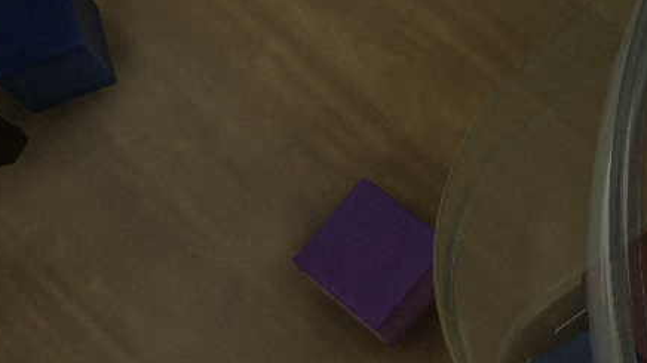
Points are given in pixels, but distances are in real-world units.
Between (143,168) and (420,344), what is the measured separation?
0.087 m

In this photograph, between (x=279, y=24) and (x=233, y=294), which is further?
(x=279, y=24)

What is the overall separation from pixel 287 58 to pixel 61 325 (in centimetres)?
9.1

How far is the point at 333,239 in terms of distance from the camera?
256 mm

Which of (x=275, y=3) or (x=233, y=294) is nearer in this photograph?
(x=233, y=294)

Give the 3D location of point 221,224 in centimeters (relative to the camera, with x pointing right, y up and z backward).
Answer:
(-2.6, -1.1, -29.0)

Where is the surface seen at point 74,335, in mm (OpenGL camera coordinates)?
(-63, -39, -288)

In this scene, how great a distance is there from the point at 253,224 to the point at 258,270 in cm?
1.2

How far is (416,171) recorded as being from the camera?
0.284m

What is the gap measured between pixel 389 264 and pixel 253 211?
0.051 metres

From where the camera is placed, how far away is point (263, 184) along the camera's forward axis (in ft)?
0.955

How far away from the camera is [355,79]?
295 mm

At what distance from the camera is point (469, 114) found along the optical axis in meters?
0.286

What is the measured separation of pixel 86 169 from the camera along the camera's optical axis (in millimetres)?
302

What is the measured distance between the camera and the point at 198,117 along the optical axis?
300 millimetres

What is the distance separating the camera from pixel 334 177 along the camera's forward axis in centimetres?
28.8
